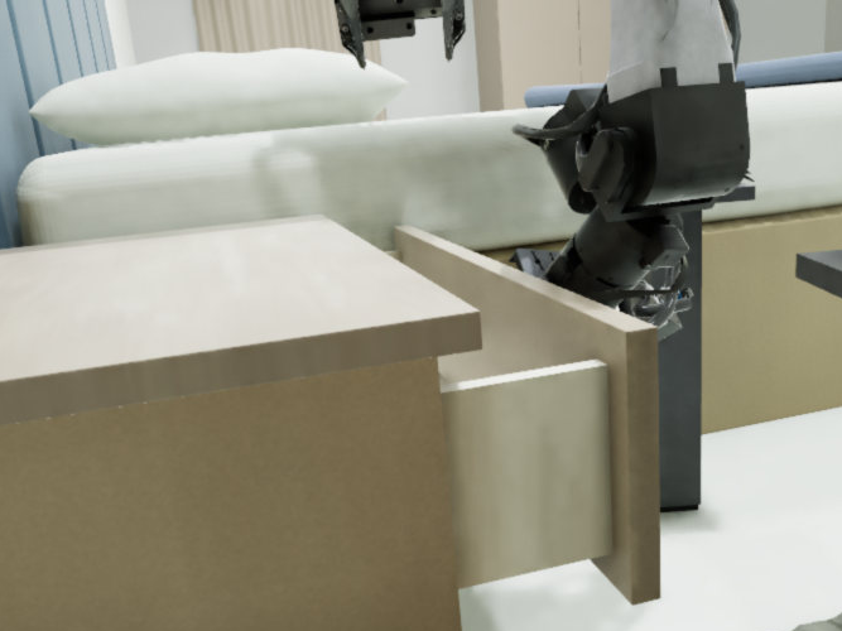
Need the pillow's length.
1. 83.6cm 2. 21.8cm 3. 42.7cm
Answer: 3
